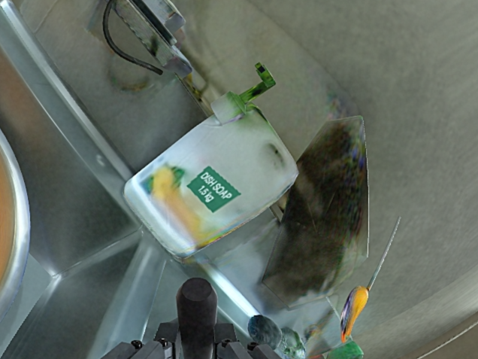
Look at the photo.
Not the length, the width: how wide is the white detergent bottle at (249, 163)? 14.7 centimeters.
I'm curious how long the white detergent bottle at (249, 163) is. 22.7 centimeters.
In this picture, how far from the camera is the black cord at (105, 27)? 31.1 centimeters.
